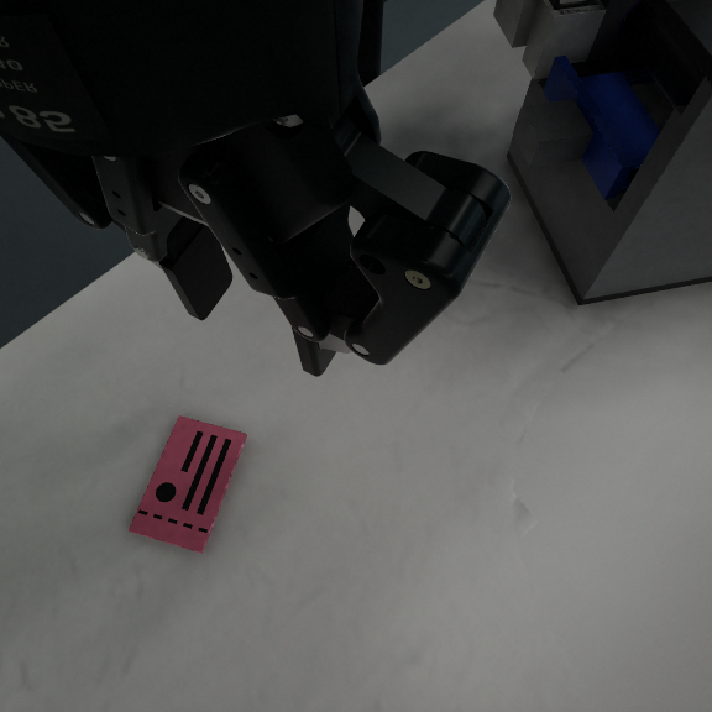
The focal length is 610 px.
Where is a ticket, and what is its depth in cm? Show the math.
Position in the image: (181, 483)
Endpoints: (165, 542), (210, 424)
Size in the image = √((210 − 165)² + (542 − 424)²) = 126 px
Physical size ≈ 5.6 cm
Distance = focal length × physical size ÷ size in the image = 610 × 5.6 ÷ 126 = 27.1 cm
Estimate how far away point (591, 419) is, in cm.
29.1
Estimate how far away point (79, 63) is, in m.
0.079
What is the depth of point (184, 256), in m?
0.195
